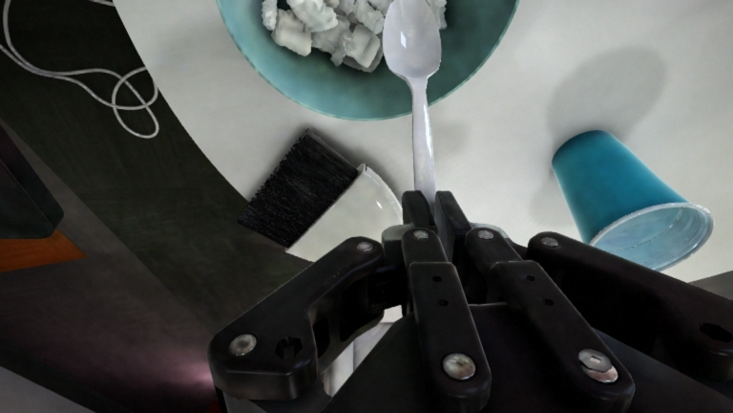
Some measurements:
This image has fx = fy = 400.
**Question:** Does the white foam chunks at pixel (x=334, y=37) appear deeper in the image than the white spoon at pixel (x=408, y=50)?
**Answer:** Yes

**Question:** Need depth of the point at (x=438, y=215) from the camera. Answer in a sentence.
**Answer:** In camera coordinates, the point at (x=438, y=215) has a depth of 16.2 centimetres.

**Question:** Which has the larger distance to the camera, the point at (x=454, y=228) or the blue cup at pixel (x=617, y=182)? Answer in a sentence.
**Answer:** Between the point at (x=454, y=228) and the blue cup at pixel (x=617, y=182), the greater distance from the camera belongs to the blue cup at pixel (x=617, y=182).

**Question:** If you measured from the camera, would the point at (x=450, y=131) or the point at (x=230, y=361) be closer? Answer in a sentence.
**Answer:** In the depth comparison of the point at (x=450, y=131) and the point at (x=230, y=361), the closer one is the point at (x=230, y=361).

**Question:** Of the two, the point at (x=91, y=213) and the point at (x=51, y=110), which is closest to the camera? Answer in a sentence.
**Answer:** Of the point at (x=51, y=110) and the point at (x=91, y=213), the one nearer the lens is the point at (x=51, y=110).

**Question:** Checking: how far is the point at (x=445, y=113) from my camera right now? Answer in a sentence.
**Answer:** From the lens, the point at (x=445, y=113) is about 35.9 centimetres away.

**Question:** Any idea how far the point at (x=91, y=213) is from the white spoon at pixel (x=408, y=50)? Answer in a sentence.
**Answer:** The distance separating the point at (x=91, y=213) and the white spoon at pixel (x=408, y=50) is roughly 162.6 centimetres.

